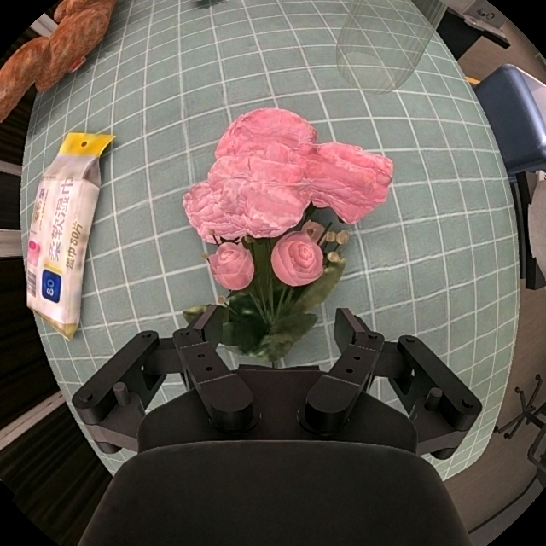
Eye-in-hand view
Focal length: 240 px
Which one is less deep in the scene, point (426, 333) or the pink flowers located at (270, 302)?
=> pink flowers located at (270, 302)
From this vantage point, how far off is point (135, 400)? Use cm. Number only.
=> 7
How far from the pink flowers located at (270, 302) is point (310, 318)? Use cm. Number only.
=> 3
